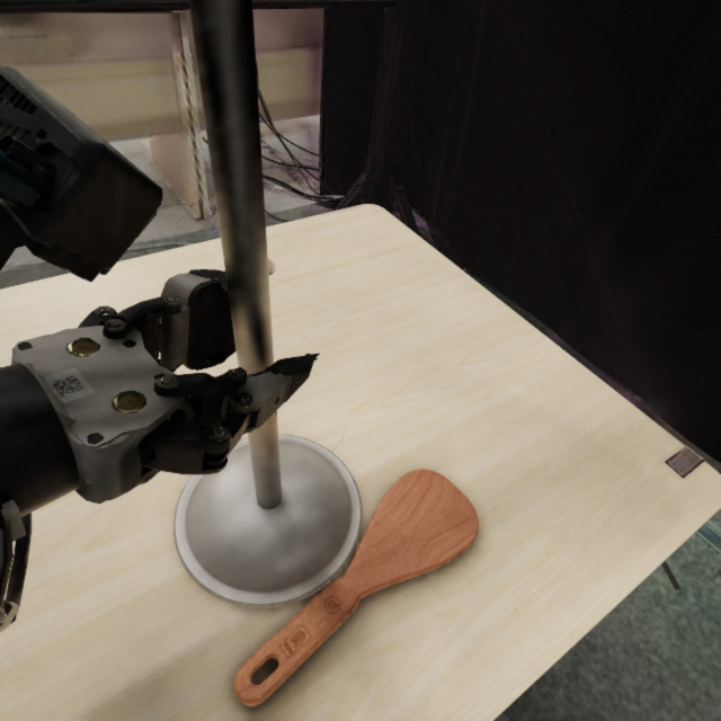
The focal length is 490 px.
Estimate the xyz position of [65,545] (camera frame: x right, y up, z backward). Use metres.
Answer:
(-0.219, -0.138, -0.363)

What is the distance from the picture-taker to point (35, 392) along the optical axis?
0.178 m

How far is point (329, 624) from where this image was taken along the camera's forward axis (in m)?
0.333

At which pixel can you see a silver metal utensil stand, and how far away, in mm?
(266, 560), 357 mm

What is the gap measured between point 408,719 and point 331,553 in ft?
0.376

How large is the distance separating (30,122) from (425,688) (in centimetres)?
36.4

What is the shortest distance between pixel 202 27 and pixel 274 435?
223 mm

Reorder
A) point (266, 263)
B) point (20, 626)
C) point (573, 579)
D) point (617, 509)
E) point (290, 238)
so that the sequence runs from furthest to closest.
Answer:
point (290, 238) > point (617, 509) > point (573, 579) > point (20, 626) > point (266, 263)

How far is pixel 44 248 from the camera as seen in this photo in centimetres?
14.0

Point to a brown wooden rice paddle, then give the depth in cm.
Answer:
[432,526], 39.4 cm

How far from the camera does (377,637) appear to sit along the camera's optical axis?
1.115ft

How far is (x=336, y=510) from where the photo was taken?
393 mm

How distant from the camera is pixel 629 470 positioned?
462 mm

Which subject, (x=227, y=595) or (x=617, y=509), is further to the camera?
(x=617, y=509)

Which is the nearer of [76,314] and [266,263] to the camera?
[266,263]

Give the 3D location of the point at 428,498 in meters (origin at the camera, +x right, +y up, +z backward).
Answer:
(0.058, -0.116, -0.412)

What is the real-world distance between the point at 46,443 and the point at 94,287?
1.516ft

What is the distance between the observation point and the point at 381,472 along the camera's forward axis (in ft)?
1.424

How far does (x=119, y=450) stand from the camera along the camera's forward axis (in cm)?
18.5
